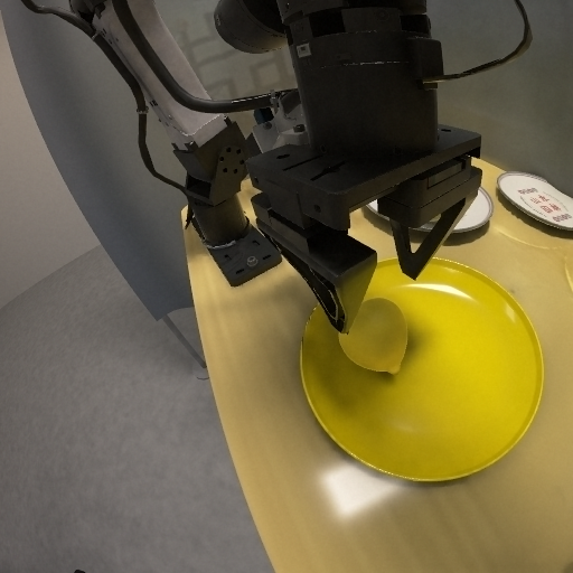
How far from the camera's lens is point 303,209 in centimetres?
9.1

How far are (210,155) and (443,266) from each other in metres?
0.27

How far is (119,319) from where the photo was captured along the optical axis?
144.4cm

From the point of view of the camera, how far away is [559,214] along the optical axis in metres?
0.28

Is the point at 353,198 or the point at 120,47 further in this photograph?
the point at 120,47

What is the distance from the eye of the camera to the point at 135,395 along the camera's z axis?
106.3cm

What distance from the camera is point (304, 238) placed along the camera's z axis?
97 millimetres

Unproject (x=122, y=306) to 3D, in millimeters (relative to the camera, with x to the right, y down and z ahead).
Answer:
(-1015, 121, 1524)

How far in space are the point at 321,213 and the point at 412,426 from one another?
0.17 meters

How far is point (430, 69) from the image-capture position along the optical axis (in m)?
0.06

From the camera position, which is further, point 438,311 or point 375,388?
point 438,311

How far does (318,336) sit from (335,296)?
0.12 meters

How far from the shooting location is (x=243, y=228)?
14.04 inches

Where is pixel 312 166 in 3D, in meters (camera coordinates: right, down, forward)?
(0.009, -0.042, 0.091)

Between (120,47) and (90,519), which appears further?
(90,519)

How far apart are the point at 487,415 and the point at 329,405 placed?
12.2cm

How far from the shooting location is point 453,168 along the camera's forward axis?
9.5cm
